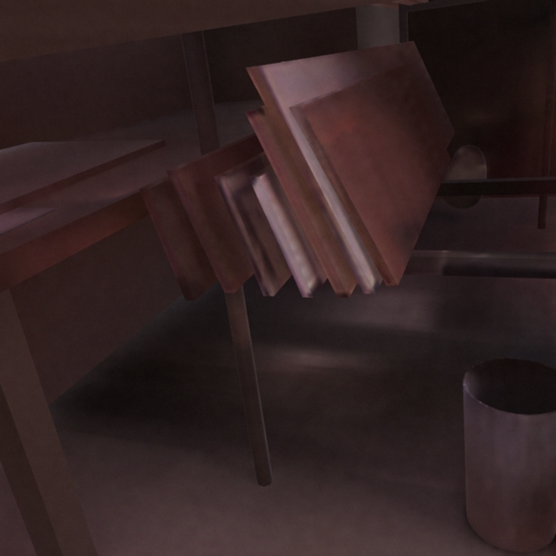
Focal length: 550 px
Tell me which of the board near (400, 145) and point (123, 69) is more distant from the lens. Comparing the board near (400, 145) with point (123, 69), the object at greater depth is point (123, 69).
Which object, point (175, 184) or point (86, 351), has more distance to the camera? Of the two, point (175, 184) and point (86, 351), the farther is point (86, 351).
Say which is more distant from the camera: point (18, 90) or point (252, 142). Of point (18, 90) and point (252, 142), the camera is farther from point (18, 90).
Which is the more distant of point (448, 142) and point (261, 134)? In this photo, of point (448, 142) and point (261, 134), the more distant one is point (448, 142).
